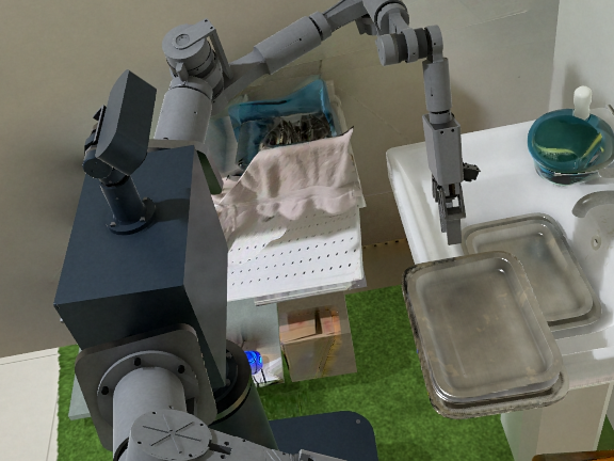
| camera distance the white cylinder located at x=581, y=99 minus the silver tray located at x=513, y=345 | 31.2 cm |
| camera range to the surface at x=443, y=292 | 119.1 cm |
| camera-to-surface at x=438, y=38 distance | 107.4 cm |
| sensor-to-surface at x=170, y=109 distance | 115.1 cm |
